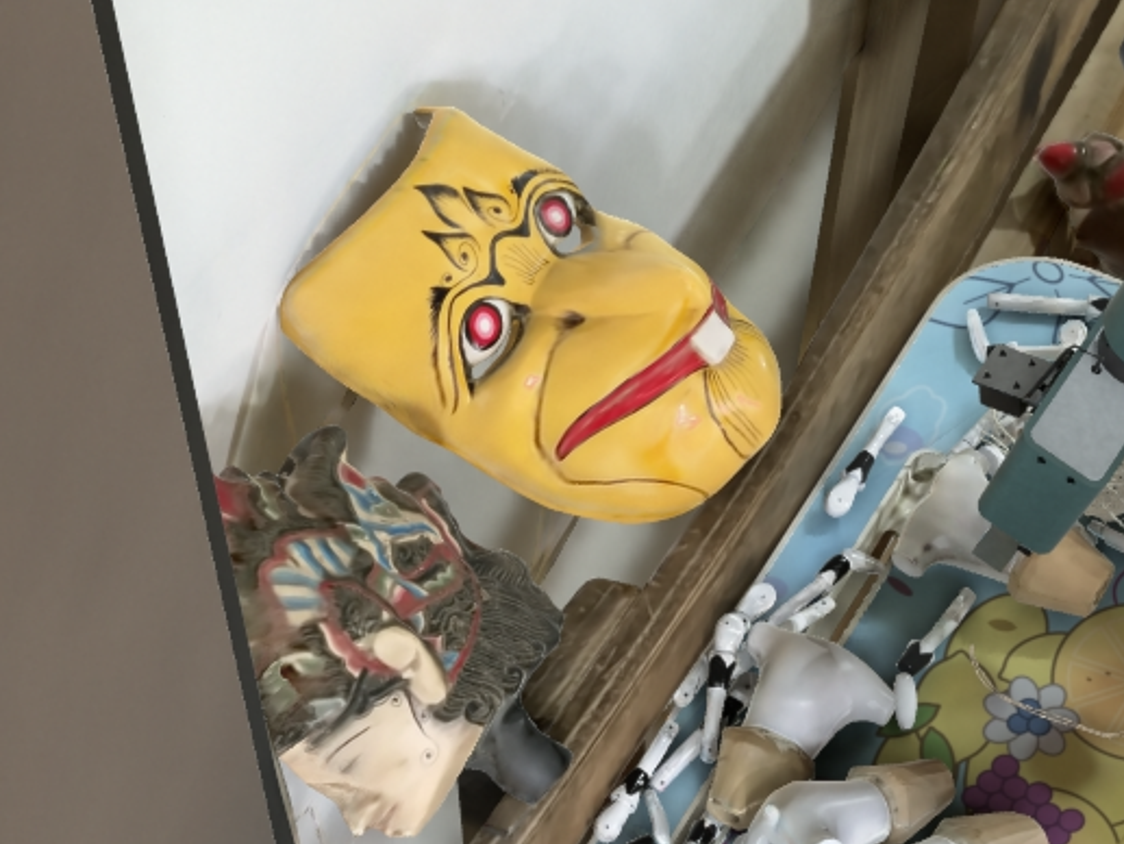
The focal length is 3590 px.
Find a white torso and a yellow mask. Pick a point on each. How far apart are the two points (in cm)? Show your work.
White torso: at (790, 718), depth ≈ 174.7 cm
Yellow mask: at (609, 320), depth ≈ 176.7 cm
Offset in the image plane ≈ 21.3 cm
Depth offset = 176.7 - 174.7 = 2.0 cm
Distance = sqrt(offset in the image plane^2 + depth offset^2) = sqrt(21.3^2 + 2.0^2) = 21.4 cm
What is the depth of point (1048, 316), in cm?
195.4
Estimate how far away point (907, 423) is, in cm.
190.6
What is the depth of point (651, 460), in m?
1.784
